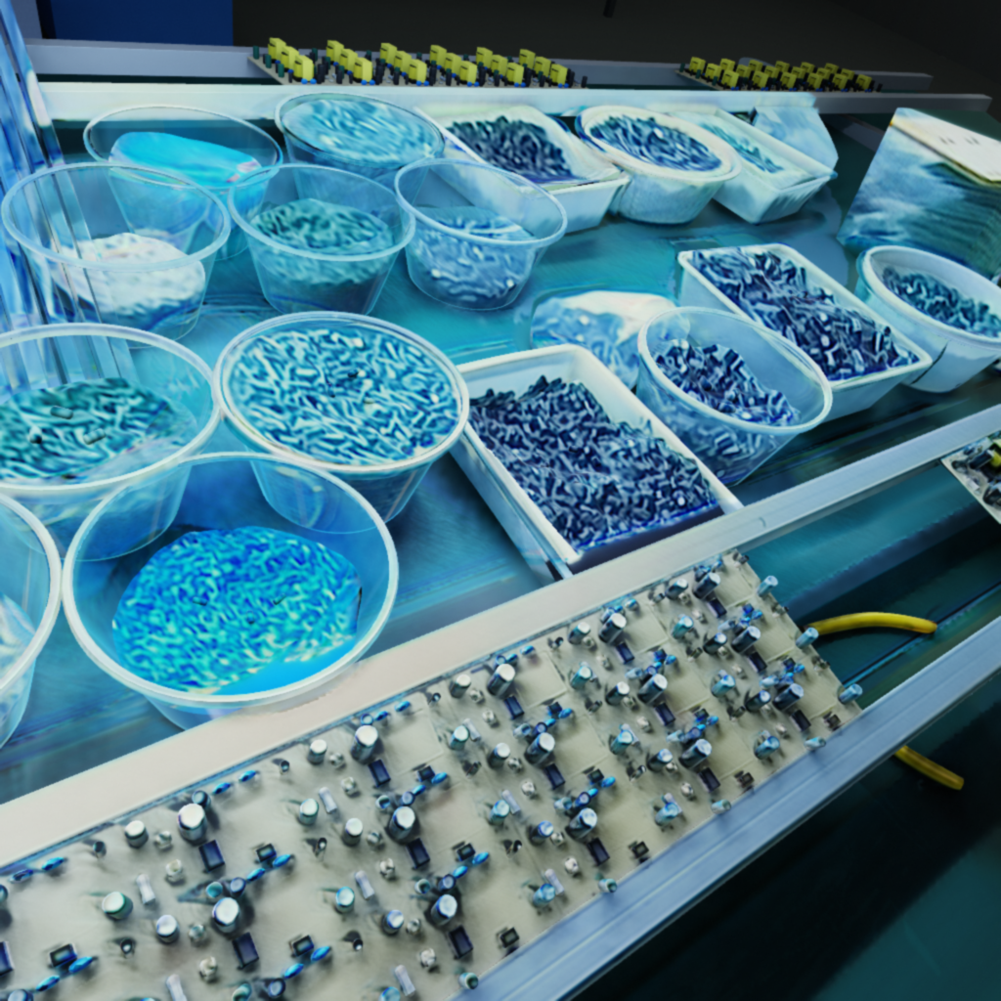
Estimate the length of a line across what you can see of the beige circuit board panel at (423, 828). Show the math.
True span ≈ 10.9 cm
Endpoints: (370, 706), (485, 970)
Apparent span = √((485 - 370)² + (970 - 706)²) = 288 px
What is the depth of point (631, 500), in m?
0.500
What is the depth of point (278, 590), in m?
0.413
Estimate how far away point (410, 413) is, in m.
0.462
